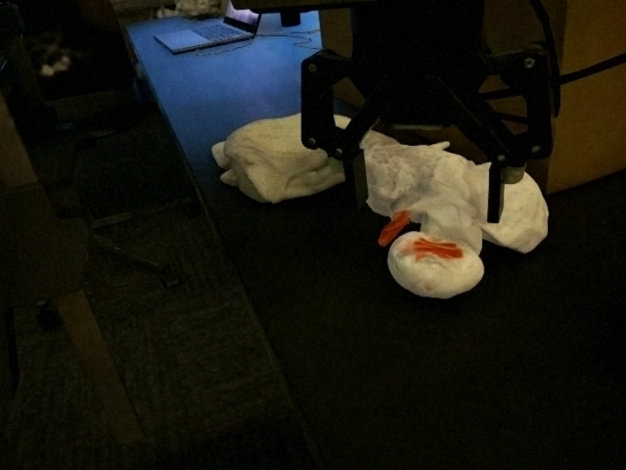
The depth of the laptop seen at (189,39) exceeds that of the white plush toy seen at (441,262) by 1.12 metres.
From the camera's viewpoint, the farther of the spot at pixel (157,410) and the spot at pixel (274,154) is the spot at pixel (157,410).
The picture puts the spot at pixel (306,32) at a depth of 1.38 metres.
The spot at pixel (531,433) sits 0.28 metres from the camera.
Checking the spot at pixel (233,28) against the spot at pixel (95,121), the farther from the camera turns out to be the spot at pixel (95,121).
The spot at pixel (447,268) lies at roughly 0.35 metres from the camera.
